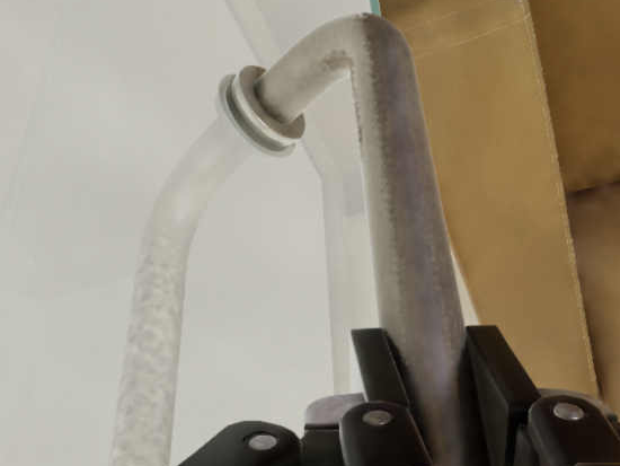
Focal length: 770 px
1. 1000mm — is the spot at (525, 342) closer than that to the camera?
Yes.
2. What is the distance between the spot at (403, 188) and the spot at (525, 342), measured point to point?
Somewhere around 682mm.
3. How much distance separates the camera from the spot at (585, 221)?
I'd estimate 1008mm.
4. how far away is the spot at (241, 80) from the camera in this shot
I'd estimate 269mm.
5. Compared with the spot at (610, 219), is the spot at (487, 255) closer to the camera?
Yes.
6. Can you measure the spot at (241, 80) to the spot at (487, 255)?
Looks like 486mm.
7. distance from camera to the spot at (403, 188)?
Maybe 184mm.
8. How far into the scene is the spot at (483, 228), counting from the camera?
684mm.
